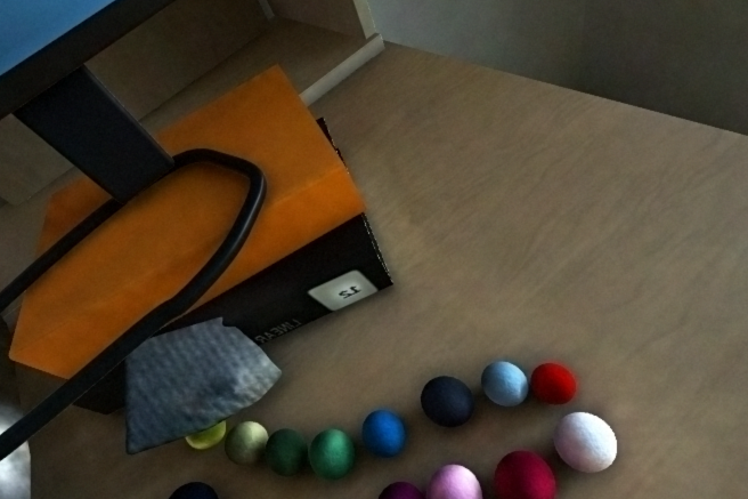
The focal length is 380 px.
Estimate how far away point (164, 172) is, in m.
0.289
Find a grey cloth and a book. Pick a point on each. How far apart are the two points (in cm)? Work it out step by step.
Grey cloth: at (165, 393), depth ≈ 22.5 cm
Book: at (299, 290), depth ≈ 24.8 cm
Gap in the image plane ≈ 9.5 cm
Depth gap = 24.8 − 22.5 = 2.3 cm
Total distance = √(gap in the image plane² + depth gap²) = √(9.5² + 2.3²) = 9.8 cm
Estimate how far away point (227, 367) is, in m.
0.239
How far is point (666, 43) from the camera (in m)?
0.957
